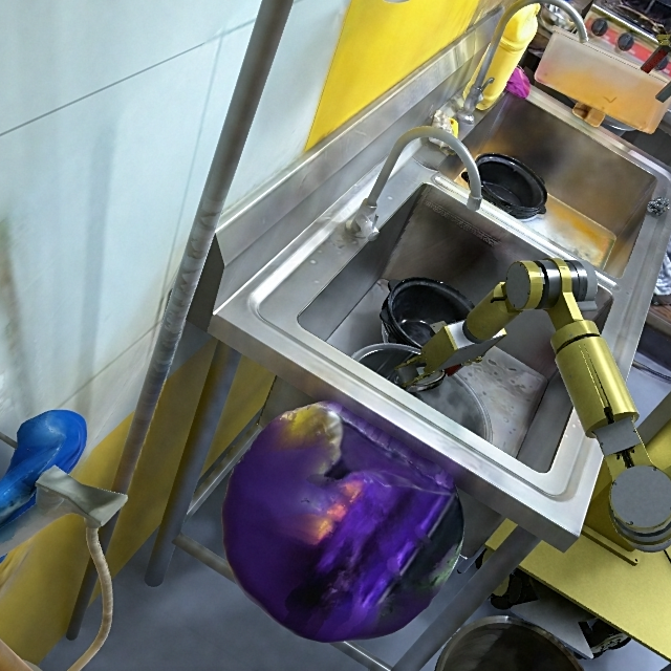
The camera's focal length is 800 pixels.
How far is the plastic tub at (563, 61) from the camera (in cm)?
191.8
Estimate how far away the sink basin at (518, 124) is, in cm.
192.7
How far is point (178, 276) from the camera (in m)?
0.773
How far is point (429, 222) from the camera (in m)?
1.543
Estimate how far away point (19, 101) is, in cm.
54.4
